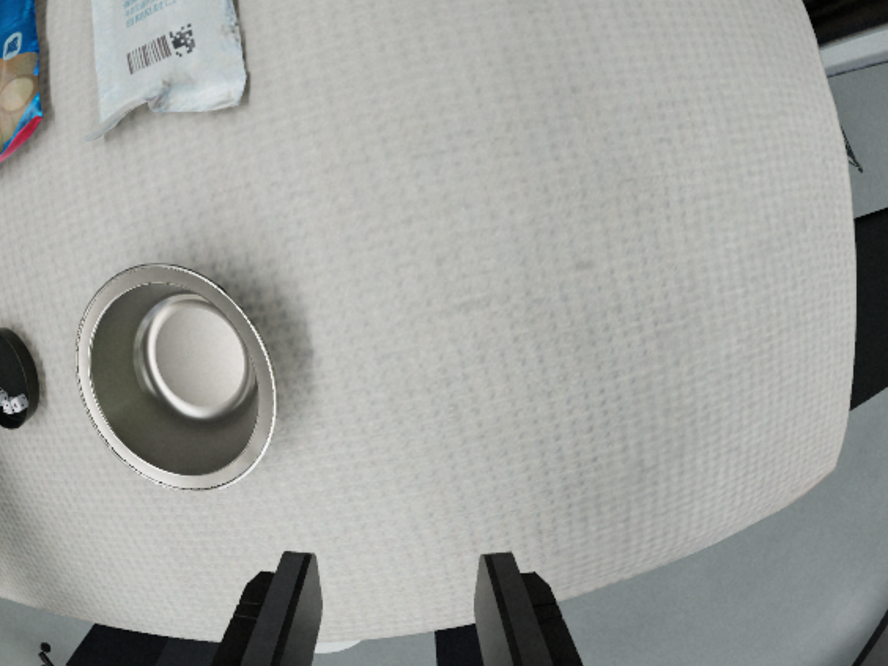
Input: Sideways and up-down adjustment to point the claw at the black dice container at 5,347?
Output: 31 cm left, then 1 cm up
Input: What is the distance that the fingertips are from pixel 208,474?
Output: 17 cm
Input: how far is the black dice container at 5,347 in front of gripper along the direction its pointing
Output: 17 cm
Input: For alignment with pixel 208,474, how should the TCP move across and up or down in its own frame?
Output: 11 cm left, then 5 cm down
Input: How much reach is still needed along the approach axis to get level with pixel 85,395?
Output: 13 cm
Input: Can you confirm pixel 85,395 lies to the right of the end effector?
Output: no
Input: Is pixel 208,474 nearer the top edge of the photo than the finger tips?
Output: yes
